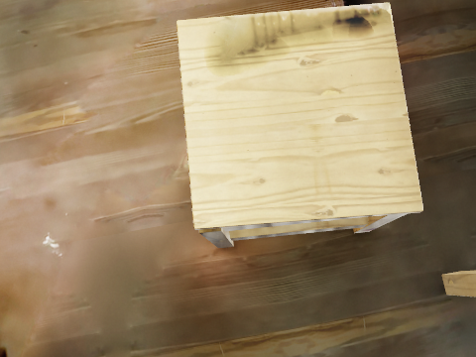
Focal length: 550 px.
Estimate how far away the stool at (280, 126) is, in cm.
96.0
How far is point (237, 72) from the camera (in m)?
0.989
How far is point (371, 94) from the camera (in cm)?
97.2
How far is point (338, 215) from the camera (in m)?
0.935
